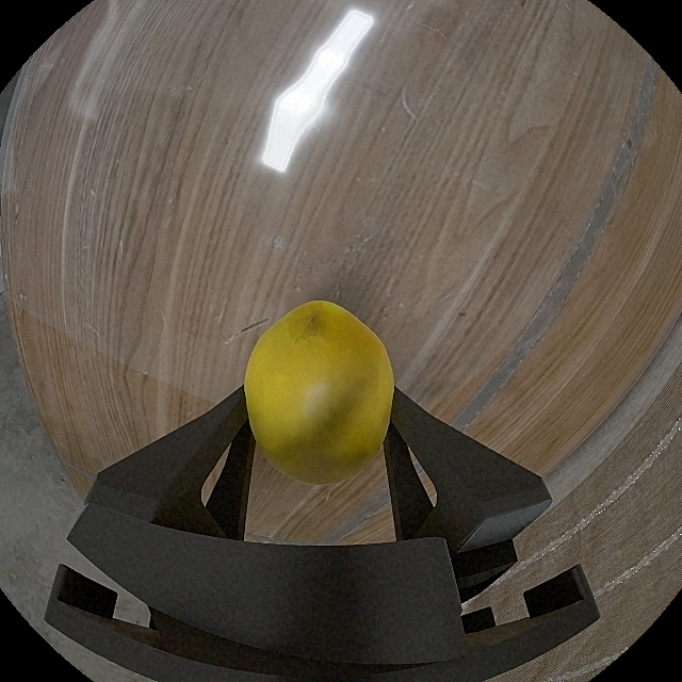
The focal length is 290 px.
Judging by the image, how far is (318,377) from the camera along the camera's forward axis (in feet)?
0.263

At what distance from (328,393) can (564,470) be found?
1.480 feet

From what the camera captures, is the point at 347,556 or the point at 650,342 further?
the point at 650,342

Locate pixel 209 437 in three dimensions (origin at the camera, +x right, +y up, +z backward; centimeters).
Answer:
(-3.3, -2.4, -6.5)

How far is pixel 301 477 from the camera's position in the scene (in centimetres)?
9.5

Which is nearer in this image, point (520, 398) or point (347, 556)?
point (347, 556)

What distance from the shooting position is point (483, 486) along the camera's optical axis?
0.048 meters

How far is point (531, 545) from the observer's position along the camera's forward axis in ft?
0.998

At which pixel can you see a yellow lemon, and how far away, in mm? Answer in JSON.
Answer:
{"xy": [307, 416], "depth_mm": 80}

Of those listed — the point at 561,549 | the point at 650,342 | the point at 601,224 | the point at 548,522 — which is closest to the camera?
the point at 601,224

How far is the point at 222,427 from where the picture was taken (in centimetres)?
7.3

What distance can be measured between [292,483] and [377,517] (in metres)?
0.147

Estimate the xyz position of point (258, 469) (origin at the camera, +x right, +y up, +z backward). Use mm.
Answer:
(-85, -132, -270)

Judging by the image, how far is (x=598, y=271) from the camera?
6.60 inches

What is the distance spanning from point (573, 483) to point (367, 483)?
315 millimetres

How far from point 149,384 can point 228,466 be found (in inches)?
6.57

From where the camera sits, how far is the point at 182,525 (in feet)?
0.151

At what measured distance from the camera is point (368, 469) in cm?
27.5
